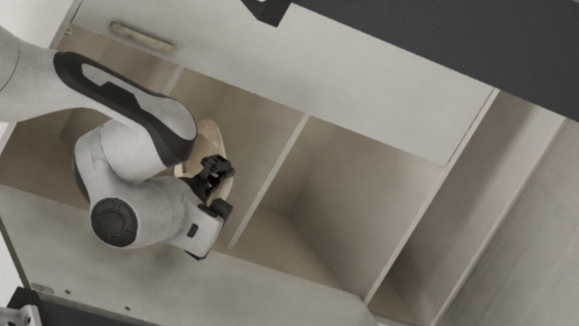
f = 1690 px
Going straight from the surface at (495, 262) to the surface at (572, 324) covers 0.2 m.
Looking at the surface at (92, 205) and the surface at (321, 278), the camera sits closer to the surface at (92, 205).
The segment joining the surface at (307, 264) and the surface at (92, 205) has a length of 0.6 m.
In this image, the depth of the surface at (363, 291) is roughly 2.8 m.
Taking depth into account, the surface at (363, 291) and the surface at (452, 232) are 0.2 m apart.
